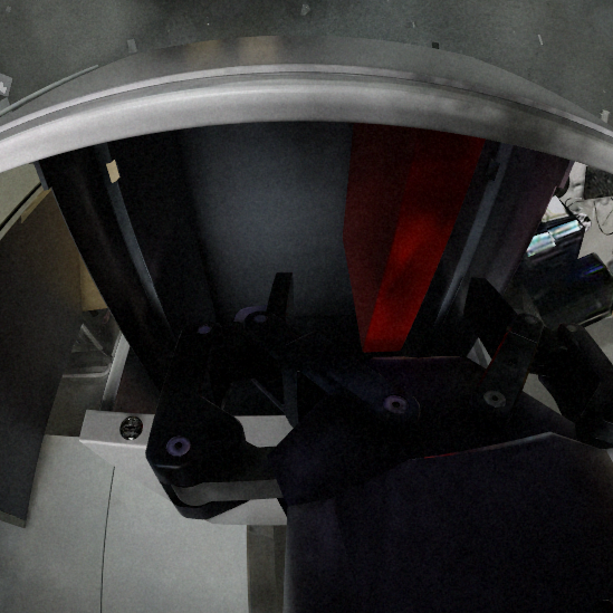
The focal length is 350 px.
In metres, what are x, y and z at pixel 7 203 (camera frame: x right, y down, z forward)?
(-0.567, -0.201, 0.466)

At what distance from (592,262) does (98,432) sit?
0.98 m

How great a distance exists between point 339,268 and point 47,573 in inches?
41.47

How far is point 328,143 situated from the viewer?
0.38 meters

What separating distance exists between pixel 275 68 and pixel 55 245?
84.2 cm

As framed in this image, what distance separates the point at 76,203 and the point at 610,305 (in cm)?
100.5

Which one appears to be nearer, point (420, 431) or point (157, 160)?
point (420, 431)

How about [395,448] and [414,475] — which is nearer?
[414,475]

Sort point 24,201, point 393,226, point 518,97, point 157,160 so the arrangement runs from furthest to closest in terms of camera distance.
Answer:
1. point 24,201
2. point 157,160
3. point 393,226
4. point 518,97

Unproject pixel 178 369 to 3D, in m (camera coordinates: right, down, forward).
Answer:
(-0.036, 0.017, 0.093)

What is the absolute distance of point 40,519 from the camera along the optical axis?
2.093ft

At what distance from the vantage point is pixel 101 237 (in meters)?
0.23

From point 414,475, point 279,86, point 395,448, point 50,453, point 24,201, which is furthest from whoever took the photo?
point 50,453

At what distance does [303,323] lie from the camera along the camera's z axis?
592 millimetres

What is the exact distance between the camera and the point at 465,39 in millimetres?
1135

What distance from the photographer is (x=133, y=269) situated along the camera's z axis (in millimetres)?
292

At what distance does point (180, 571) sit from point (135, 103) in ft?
2.74

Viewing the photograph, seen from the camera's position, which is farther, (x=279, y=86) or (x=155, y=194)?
(x=155, y=194)

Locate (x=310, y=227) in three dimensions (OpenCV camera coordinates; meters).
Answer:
(0.006, -0.109, 0.467)

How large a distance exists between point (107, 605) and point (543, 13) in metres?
2.66

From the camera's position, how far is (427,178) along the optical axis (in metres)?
0.19

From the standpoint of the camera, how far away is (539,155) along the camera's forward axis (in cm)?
18.6

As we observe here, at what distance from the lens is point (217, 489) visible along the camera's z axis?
0.07 metres
